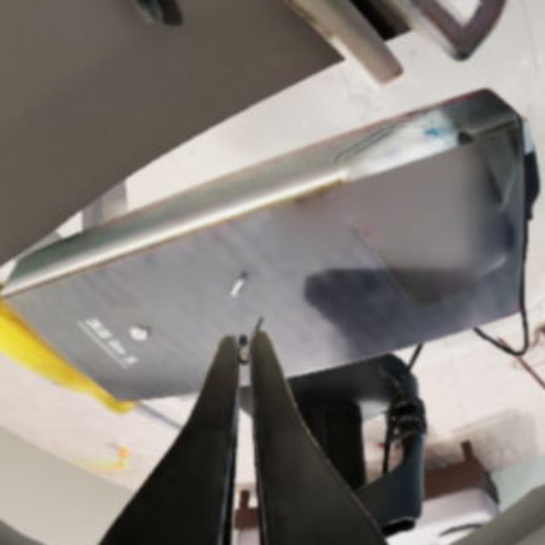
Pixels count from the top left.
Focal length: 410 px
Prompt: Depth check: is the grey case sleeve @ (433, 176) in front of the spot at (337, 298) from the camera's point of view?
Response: Yes.

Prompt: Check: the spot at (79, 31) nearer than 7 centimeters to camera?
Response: No.

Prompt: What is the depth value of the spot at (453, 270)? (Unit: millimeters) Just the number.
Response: 138

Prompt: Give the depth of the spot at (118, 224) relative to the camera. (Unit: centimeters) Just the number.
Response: 14.6

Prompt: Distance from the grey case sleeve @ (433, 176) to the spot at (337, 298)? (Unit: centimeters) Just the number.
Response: 5.6

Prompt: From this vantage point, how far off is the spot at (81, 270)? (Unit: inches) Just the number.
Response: 5.5

